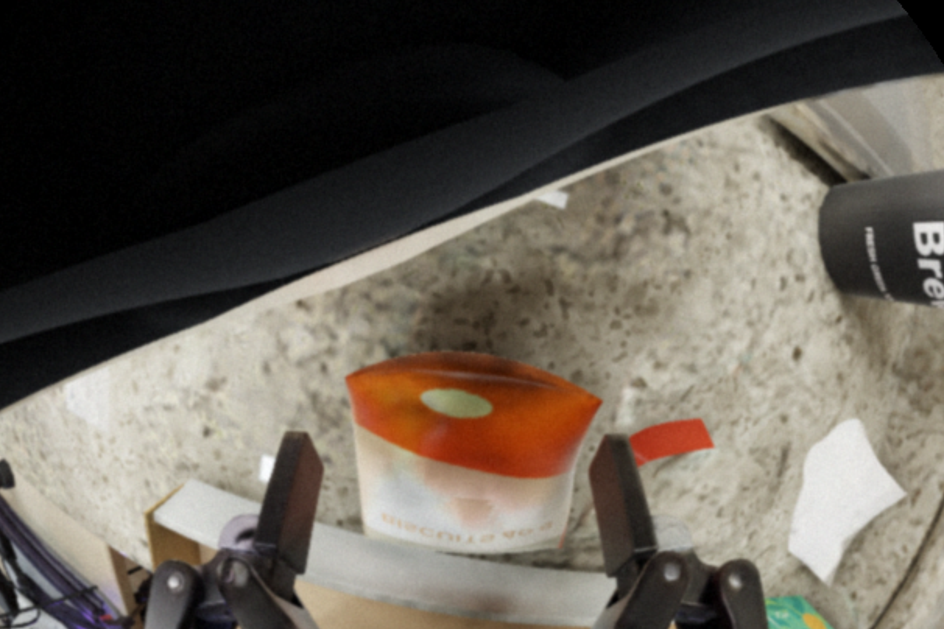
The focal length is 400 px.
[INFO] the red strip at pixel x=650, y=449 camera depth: 16.4 cm.
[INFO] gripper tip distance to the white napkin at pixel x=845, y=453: 27.6 cm.
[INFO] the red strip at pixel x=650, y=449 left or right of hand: Right.
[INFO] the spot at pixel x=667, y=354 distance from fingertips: 11.0 cm.
